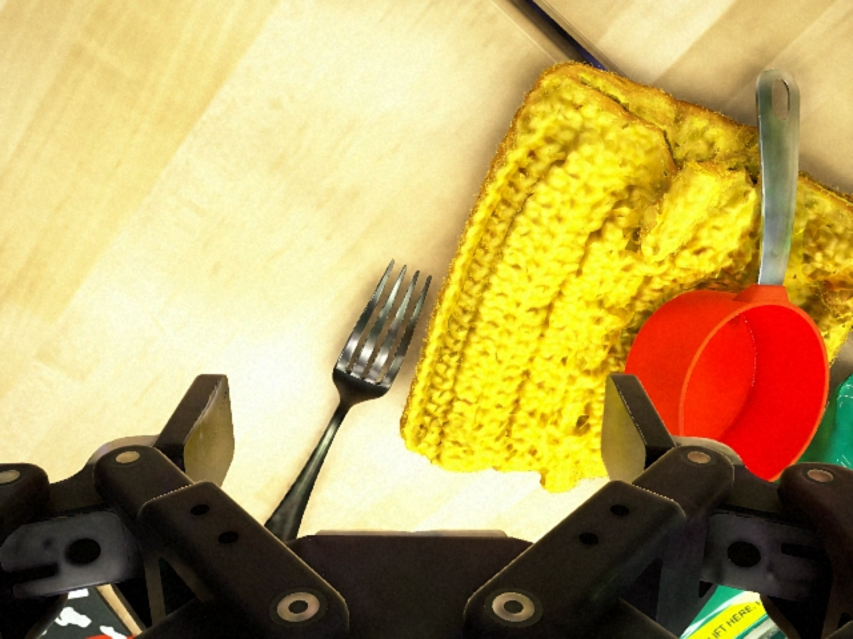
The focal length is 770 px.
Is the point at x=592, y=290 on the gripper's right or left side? Hmm, right.
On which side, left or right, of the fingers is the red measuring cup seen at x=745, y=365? Right.
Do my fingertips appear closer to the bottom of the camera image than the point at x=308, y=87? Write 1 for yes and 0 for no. 1.
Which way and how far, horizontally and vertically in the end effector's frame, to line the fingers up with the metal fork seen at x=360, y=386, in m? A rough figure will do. The in-plane displacement from the gripper axis to the metal fork seen at x=360, y=386 amounts to 0.03 m to the left and 0.06 m down.
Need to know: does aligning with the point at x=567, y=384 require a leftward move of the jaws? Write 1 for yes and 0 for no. 0
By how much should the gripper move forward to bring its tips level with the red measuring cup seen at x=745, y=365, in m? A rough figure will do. Approximately 0.12 m.
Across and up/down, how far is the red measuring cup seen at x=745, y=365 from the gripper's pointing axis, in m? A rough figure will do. Move the gripper 0.13 m to the right and 0.04 m down.
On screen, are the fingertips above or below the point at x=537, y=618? In the frame, the fingertips are above the point at x=537, y=618.
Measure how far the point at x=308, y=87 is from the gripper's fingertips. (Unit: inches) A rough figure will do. Distance is 6 in.
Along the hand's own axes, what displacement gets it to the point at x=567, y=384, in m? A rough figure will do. Using the gripper's own axes, the move from the fingertips to the point at x=567, y=384 is 0.06 m to the right, 0.05 m down and 0.10 m forward.
